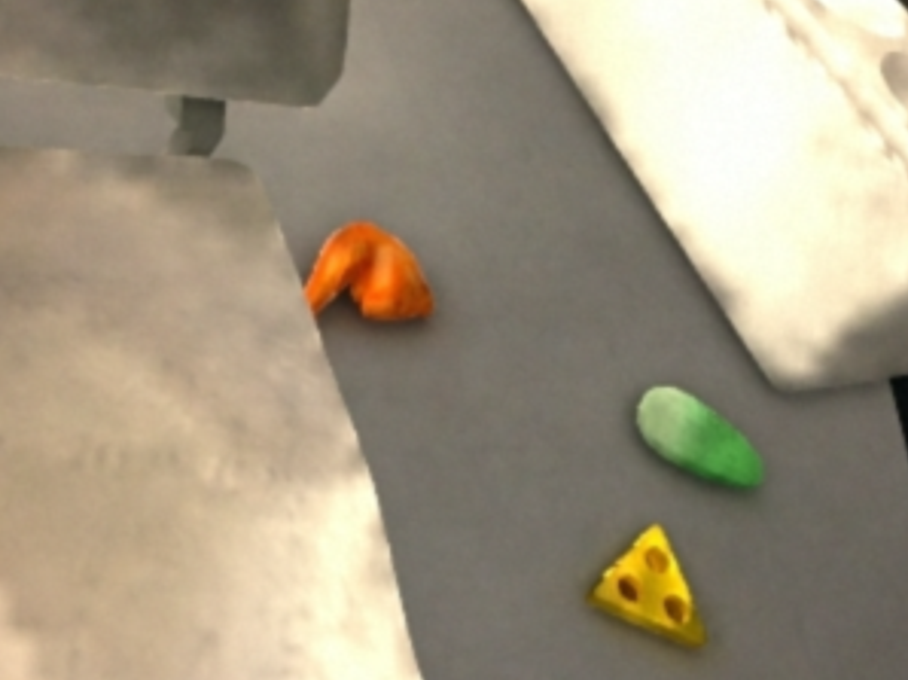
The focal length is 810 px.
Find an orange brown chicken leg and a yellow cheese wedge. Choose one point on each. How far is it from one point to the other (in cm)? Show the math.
Orange brown chicken leg: pixel (394, 291), depth ≈ 35.5 cm
Yellow cheese wedge: pixel (668, 611), depth ≈ 33.6 cm
Difference in the image plane ≈ 17.8 cm
Depth difference = 35.5 − 33.6 = 1.9 cm
Total distance = √(difference in the image plane² + depth difference²) = √(17.8² + 1.9²) = 17.9 cm
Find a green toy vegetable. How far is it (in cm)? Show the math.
Location: (720, 443)
Edges: (642, 402), (760, 481)
Apparent span = √((760 − 642)² + (481 − 402)²) = 142 px
Physical span ≈ 7.1 cm
Distance from the camera = focal length × physical span ÷ apparent span = 810 × 7.1 ÷ 142 = 40.5 cm
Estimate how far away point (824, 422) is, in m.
0.458
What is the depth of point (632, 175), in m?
0.521
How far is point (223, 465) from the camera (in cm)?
19.4
